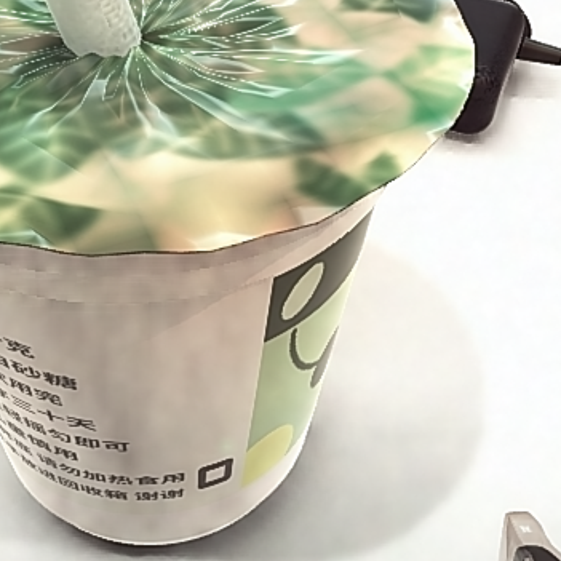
The white straw at pixel [98, 23] is how far from the camera? (Unit: inches) Round it.
Answer:
5 inches.
The spot at pixel [406, 82] is how far from the camera? (Unit: inches) Round it.
Answer:
5 inches.
The spot at pixel [497, 147] is how far from the camera? (Unit: inches) Round it.
Answer:
11 inches.
The spot at pixel [304, 269] is how far from the camera? (Unit: inches) Round it.
Answer:
5 inches.
The spot at pixel [216, 291] is how far from the camera? (Unit: inches) Round it.
Answer:
4 inches.
